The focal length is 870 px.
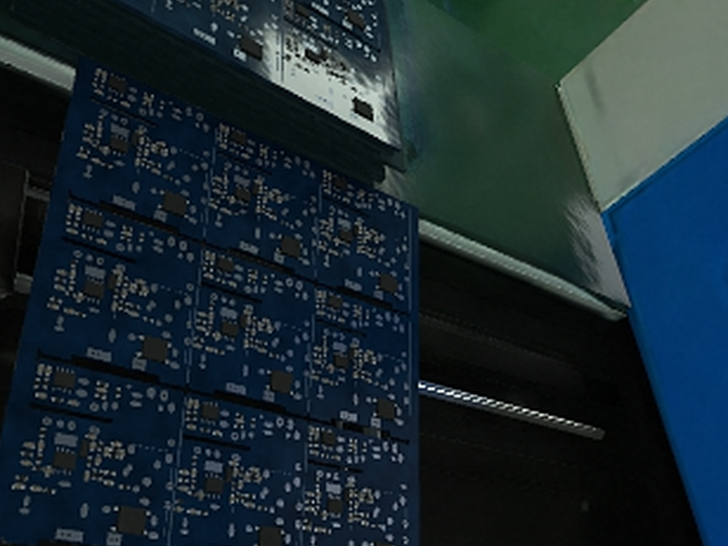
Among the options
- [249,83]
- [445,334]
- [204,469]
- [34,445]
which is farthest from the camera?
[445,334]

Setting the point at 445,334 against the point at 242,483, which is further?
the point at 445,334

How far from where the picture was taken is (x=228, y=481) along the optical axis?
0.834 ft

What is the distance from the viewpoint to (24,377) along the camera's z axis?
9.19 inches

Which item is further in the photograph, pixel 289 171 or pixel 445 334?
pixel 445 334

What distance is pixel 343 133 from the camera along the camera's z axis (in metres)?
0.298

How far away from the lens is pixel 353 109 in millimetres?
294

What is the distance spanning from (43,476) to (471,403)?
230 millimetres

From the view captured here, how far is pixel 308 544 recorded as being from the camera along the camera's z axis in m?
0.263

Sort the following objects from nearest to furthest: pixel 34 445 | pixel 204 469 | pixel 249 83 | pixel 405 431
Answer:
pixel 34 445 < pixel 204 469 < pixel 249 83 < pixel 405 431

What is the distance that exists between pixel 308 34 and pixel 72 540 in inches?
6.98

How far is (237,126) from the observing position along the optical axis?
0.310 metres

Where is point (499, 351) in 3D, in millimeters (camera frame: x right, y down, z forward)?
(71, 41, 443)

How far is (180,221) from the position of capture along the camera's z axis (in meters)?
0.281

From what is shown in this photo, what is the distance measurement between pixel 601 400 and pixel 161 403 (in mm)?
296

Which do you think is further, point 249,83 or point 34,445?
point 249,83

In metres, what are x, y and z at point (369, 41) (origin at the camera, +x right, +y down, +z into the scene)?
(0.003, -0.085, 0.328)

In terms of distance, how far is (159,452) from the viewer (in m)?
0.247

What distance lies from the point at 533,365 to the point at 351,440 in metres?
0.192

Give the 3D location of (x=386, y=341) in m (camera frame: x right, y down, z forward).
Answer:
(0.008, 0.025, 0.314)

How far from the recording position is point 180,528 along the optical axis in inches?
9.53
